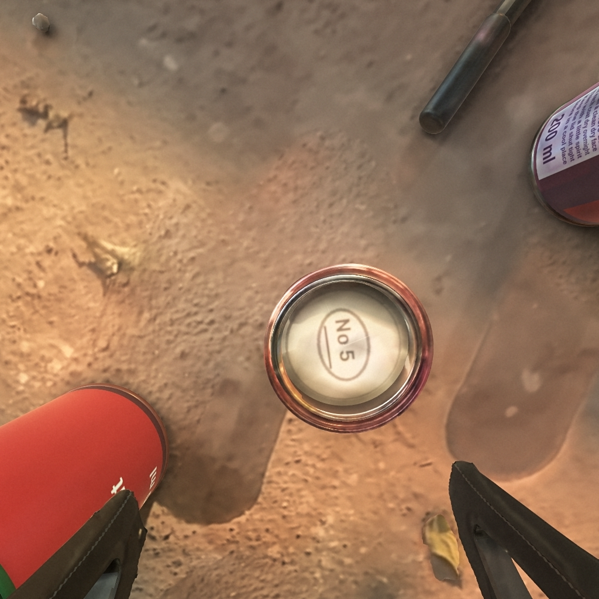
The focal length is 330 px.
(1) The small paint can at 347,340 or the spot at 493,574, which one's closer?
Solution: spot at 493,574
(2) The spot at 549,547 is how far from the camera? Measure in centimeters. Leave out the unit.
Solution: 6.1
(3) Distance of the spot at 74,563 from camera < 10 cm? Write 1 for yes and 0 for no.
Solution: 1
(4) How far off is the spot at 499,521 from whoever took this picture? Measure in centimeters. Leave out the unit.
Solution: 7.1
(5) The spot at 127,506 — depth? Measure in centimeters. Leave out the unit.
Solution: 8.4
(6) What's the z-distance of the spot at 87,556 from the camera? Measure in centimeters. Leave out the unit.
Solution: 6.7
